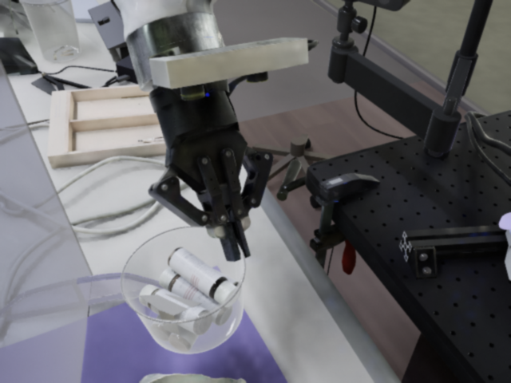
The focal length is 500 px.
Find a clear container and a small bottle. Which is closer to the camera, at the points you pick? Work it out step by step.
Clear container: at (49, 33), depth ≈ 109.0 cm
Small bottle: at (200, 280), depth ≈ 46.6 cm
Compare the depths: 46.6 < 109.0
Closer: small bottle
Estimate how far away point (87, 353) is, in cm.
57.8
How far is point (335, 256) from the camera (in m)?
1.669
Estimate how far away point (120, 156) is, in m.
0.826
